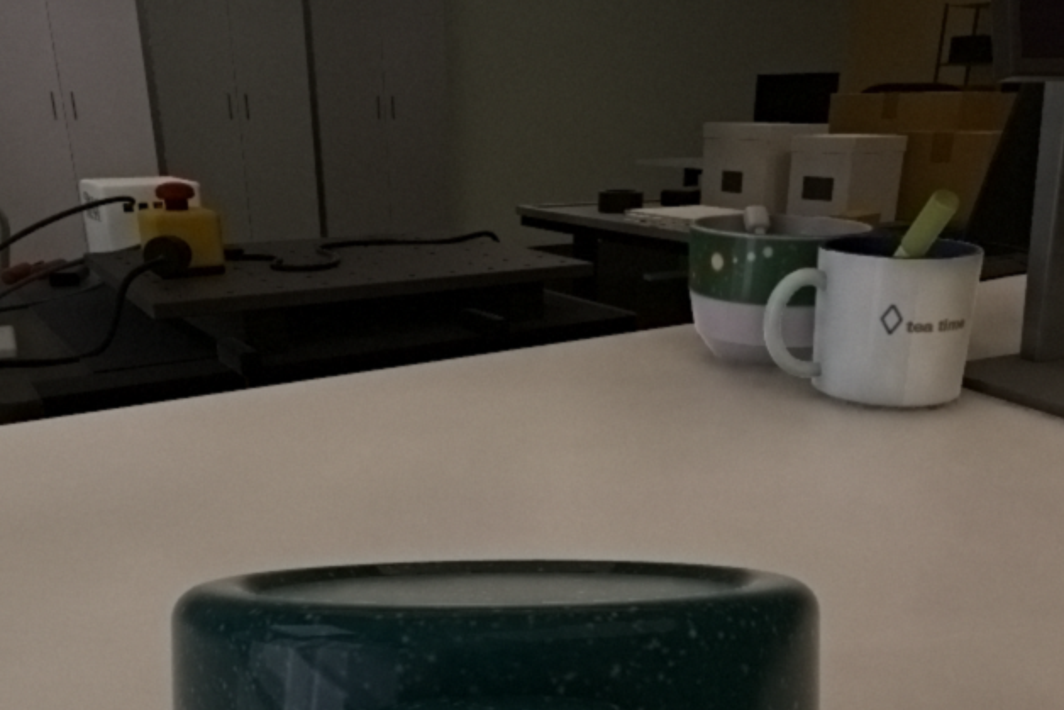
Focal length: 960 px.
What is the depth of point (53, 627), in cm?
35.1
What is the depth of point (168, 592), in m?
0.377
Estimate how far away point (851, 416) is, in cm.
59.8
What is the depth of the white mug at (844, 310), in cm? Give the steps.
Actual span: about 12.5 cm
Opposite edges: (769, 298), (970, 332)
Span in the image = sqrt((970 - 769)^2 + (332 - 298)^2) = 204 px
Depth = focal length * actual span / span in the image = 960 * 12.5 / 204 = 58.8 cm
